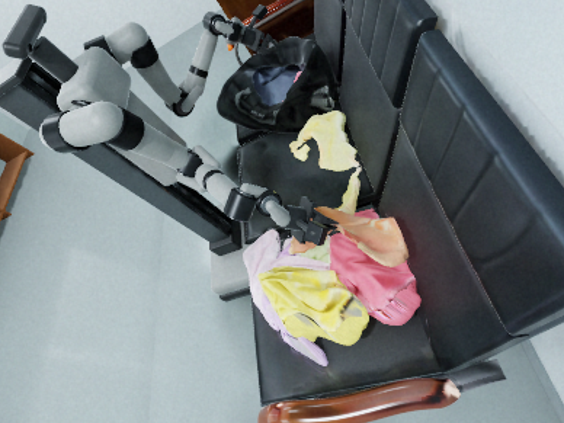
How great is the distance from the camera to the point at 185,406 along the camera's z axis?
60.46 inches

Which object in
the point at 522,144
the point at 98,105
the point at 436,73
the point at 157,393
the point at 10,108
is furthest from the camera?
the point at 157,393

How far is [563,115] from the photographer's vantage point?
1.378 feet

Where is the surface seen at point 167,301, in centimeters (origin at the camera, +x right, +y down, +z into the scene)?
(-62.8, 49.2, 185.5)

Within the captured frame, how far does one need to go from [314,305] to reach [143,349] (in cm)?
129.3

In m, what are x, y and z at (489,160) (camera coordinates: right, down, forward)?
(0.288, -0.072, 0.486)

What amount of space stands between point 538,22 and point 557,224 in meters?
0.230

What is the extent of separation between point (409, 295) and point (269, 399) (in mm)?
481

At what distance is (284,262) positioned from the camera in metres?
1.063

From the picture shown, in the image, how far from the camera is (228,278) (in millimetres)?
1510

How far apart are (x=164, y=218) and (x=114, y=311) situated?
625mm

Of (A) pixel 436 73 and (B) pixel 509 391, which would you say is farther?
(B) pixel 509 391

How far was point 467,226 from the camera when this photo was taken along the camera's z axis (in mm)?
571

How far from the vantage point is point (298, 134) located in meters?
1.379

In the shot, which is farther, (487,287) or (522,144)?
(487,287)

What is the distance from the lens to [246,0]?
163.2cm

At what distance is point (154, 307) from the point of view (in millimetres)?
1877
